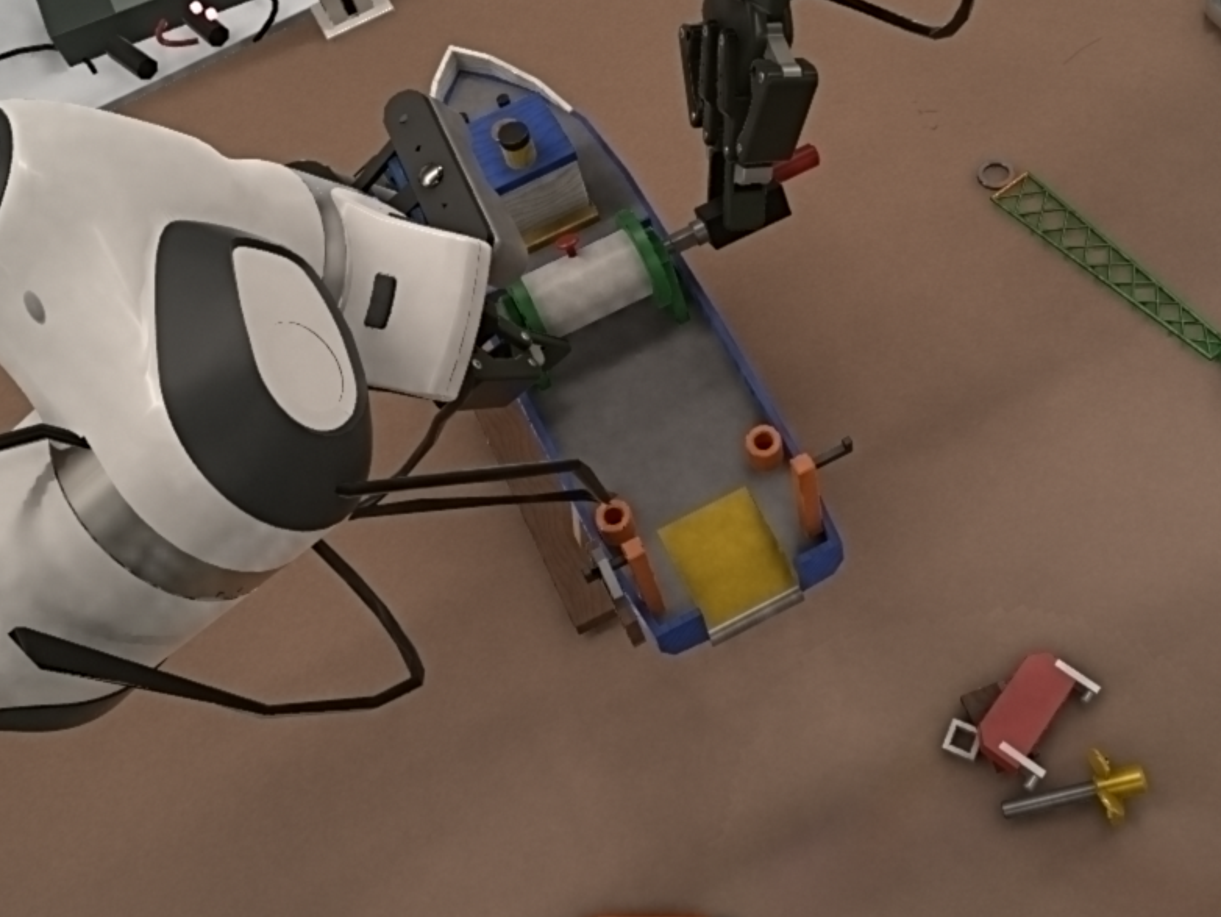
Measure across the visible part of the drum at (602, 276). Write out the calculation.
Actual span ~ 7.6 cm
Endpoints: (520, 312), (655, 253)
Apparent span = sqrt((655 - 520)**2 + (312 - 253)**2) = 147 px
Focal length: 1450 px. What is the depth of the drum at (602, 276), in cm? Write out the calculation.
Depth = focal length * actual span / apparent span = 1450 * 7.6 / 147 = 75.0 cm
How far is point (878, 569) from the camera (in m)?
0.903
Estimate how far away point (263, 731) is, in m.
0.908
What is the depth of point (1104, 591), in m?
0.871
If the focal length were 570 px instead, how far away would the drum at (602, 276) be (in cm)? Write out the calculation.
Depth = focal length * actual span / apparent span = 570 * 7.6 / 147 = 29.5 cm
